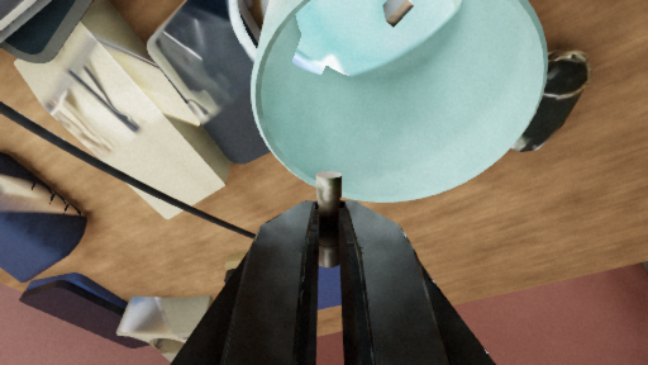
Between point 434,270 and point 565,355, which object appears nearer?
point 434,270

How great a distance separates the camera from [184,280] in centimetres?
37.4

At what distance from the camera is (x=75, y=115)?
19.8cm

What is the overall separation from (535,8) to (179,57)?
0.171 metres

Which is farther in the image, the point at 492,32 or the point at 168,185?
the point at 168,185

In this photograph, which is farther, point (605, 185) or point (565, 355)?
point (565, 355)

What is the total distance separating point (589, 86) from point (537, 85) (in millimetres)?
132

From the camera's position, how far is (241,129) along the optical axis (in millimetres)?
219

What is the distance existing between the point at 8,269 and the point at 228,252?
15.8 cm

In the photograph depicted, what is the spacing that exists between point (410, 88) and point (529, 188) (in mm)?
139

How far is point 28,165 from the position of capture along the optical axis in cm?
26.3

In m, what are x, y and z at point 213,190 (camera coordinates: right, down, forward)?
(-0.069, 0.005, 0.237)

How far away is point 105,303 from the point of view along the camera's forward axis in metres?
0.390

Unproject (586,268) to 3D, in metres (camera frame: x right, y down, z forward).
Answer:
(0.230, 0.075, 0.333)

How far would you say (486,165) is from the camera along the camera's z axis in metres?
0.127

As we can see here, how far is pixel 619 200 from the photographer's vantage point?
0.269m

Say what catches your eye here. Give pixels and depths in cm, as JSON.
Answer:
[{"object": "white cable", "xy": [237, 24], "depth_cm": 16.8}, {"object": "long black cable", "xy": [42, 131], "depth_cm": 13.7}]

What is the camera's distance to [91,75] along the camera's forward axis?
7.09 inches
